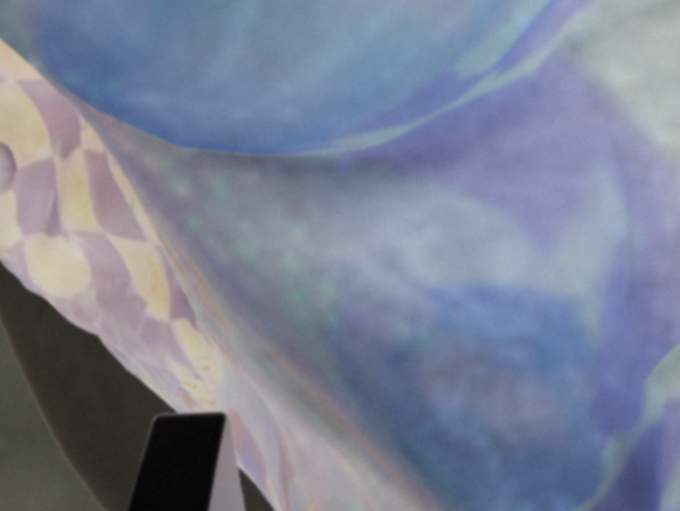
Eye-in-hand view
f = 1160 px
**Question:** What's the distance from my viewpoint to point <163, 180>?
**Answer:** ~10.1 centimetres

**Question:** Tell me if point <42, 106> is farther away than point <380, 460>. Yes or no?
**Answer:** yes

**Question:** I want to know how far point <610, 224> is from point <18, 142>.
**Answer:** ~14.7 centimetres

